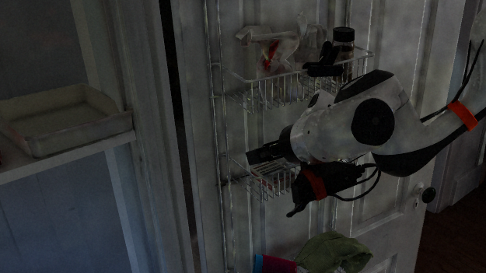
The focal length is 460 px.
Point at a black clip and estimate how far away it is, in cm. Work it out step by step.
Location: (320, 69)
Opposite edges: (315, 76), (339, 51)
Size in the image = √((339 − 315)² + (76 − 51)²) = 35 px
Actual size ≈ 6.2 cm
Depth = focal length × actual size ÷ size in the image = 460 × 6.2 ÷ 35 = 81.5 cm
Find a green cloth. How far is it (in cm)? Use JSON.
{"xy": [326, 248], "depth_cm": 108.2}
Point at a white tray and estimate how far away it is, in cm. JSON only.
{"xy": [39, 112], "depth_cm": 89.9}
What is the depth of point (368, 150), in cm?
67.6
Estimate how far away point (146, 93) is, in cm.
83.7
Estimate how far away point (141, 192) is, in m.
0.931
